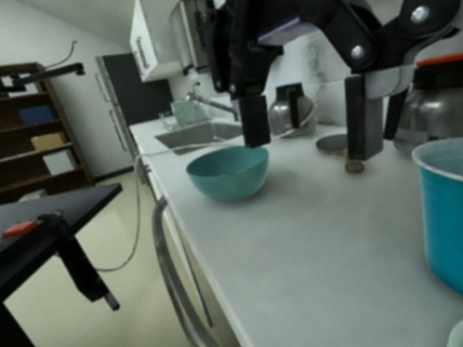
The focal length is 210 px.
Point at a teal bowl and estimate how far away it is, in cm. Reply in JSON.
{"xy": [228, 182], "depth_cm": 34.9}
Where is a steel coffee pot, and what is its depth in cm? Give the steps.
Location: (292, 108)
Edges: (286, 85), (296, 137)
Apparent span = √((296 − 286)² + (137 − 85)²) = 53 px
Real span ≈ 17.4 cm
Distance = focal length × real span / apparent span = 210 × 17.4 / 53 = 68.9 cm
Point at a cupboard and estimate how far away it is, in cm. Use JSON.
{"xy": [150, 44], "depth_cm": 151.5}
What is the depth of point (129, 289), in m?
1.299
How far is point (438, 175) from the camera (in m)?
0.154
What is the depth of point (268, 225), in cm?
30.6
